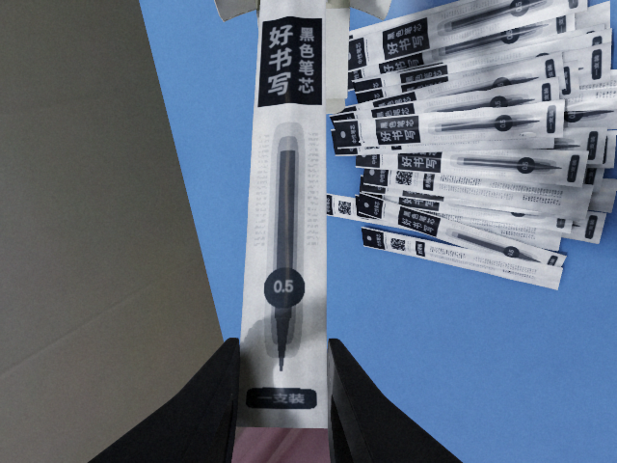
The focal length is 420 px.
- the spot at (317, 356) vs the spot at (300, 4) farther: the spot at (300, 4)
- the spot at (213, 421) vs the spot at (379, 153) farther: the spot at (379, 153)
- the spot at (490, 210) vs the spot at (567, 97) farther: the spot at (490, 210)
- the spot at (404, 204) depth from viewpoint: 38.0 cm
- estimated 3D distance, the spot at (379, 153) to the spot at (567, 97): 14.2 cm
